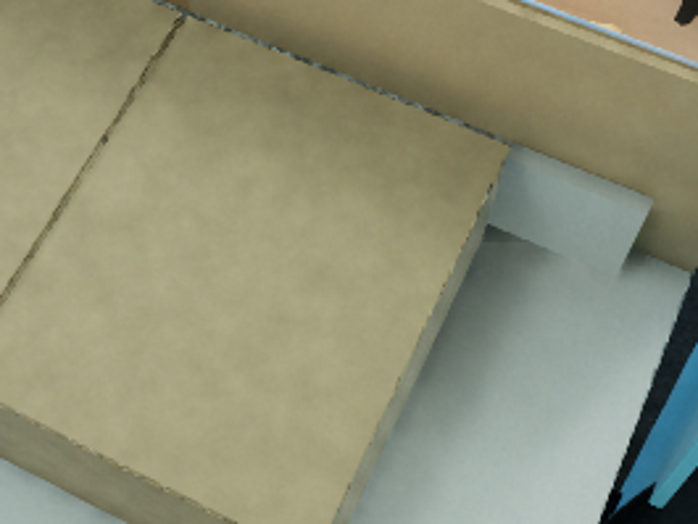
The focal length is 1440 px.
### Say the depth of pixel (341, 317). I need it in centimetres.
approximately 92.7 cm

### Let me know the depth of the cardboard shipping box at pixel (32, 301). I need it in centimetres.
approximately 91.7 cm

### Could you check if pixel (272, 217) is closer to the camera than 65 cm?
nope

### distance camera the cardboard panel at pixel (659, 135)
I need it in centimetres.
approximately 93.7 cm

### Pixel (11, 406) vs pixel (538, 296): is the first one farther from the camera?
nope

